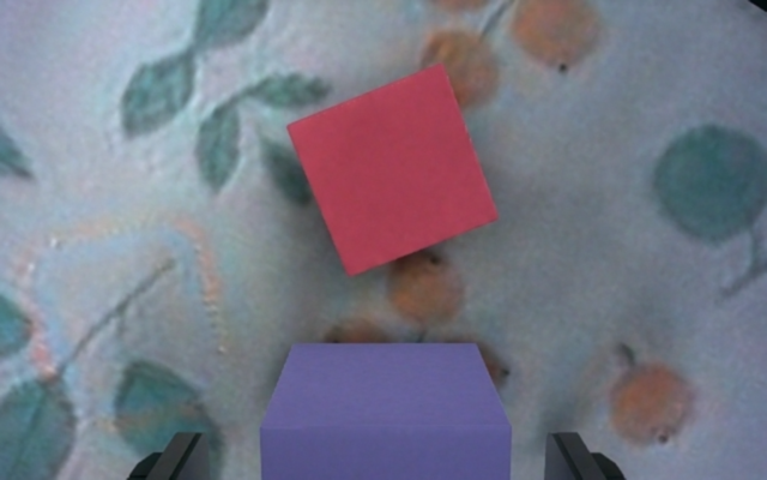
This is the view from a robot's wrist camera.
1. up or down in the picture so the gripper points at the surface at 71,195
up
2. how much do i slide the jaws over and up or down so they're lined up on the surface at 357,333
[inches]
left: 0.2 / up: 1.1
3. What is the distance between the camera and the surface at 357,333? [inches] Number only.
7.0
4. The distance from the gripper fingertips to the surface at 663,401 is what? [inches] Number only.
3.2
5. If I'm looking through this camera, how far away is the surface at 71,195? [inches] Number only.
6.8
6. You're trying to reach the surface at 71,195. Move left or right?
left
